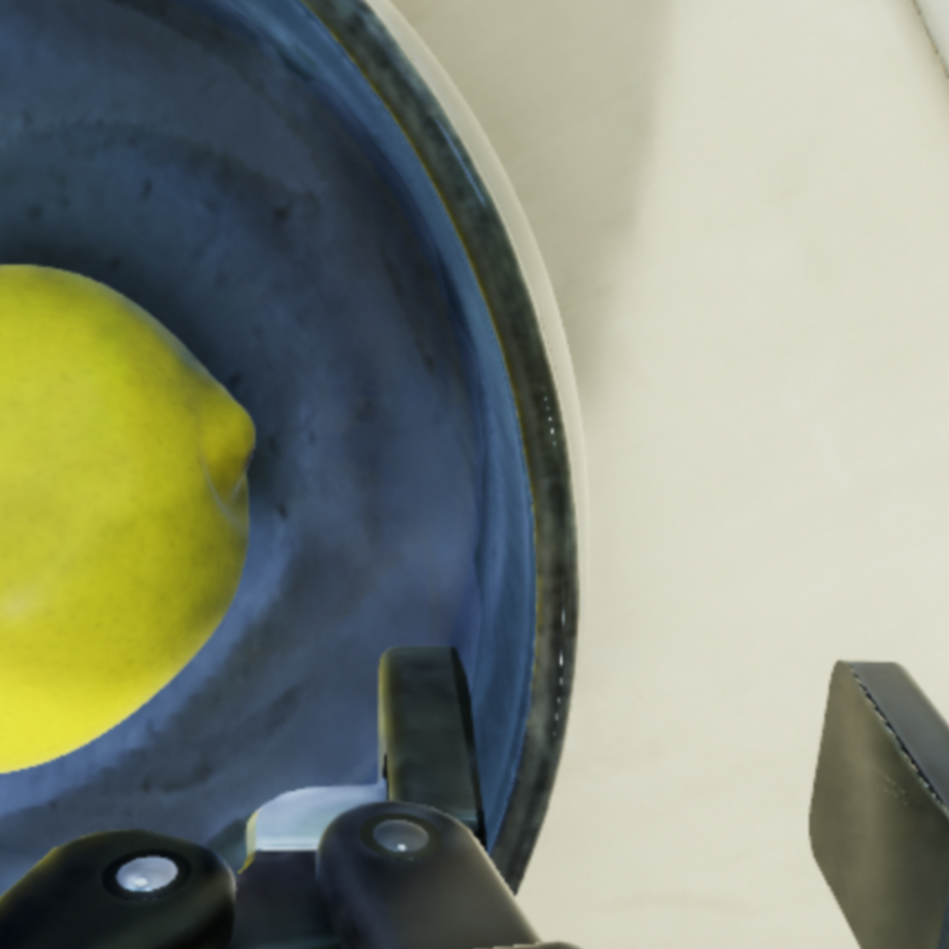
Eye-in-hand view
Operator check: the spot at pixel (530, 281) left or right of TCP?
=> left
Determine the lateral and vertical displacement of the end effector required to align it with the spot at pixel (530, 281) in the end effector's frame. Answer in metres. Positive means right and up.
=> [-0.010, 0.043]
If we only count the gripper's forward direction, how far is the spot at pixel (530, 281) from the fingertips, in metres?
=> 0.019
